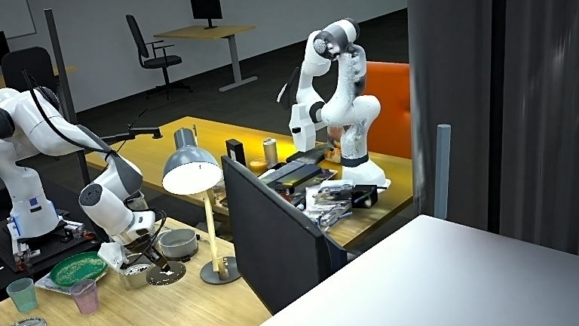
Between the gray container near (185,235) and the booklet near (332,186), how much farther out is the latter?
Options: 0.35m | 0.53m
0.35m
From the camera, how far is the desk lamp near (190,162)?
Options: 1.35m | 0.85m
1.35m
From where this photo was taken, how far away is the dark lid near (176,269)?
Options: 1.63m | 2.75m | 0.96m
1.63m
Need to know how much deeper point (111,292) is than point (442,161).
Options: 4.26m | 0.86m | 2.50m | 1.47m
0.86m
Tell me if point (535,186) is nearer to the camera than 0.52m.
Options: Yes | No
No
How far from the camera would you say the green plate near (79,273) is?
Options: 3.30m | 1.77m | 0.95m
1.77m
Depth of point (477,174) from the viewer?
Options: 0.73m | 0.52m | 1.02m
1.02m
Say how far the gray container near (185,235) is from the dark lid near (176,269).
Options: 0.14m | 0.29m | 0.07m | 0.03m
0.29m
